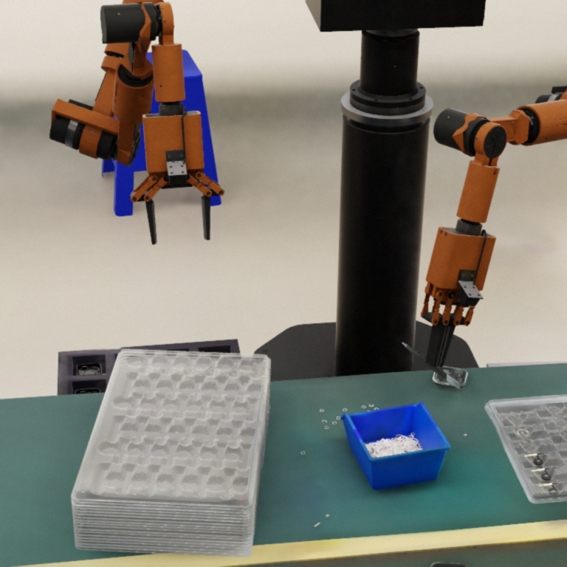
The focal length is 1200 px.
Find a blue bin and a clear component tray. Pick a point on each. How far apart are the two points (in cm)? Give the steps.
Blue bin: pixel (385, 476), depth ≈ 162.6 cm
Clear component tray: pixel (548, 431), depth ≈ 173.4 cm
Gap across the image ≈ 25.0 cm
Depth gap = 173.4 - 162.6 = 10.8 cm
Total distance = √(gap across the image² + depth gap²) = √(25.0² + 10.8²) = 27.2 cm
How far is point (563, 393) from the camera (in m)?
1.84
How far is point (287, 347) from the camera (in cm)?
257.4
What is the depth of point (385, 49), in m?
2.05
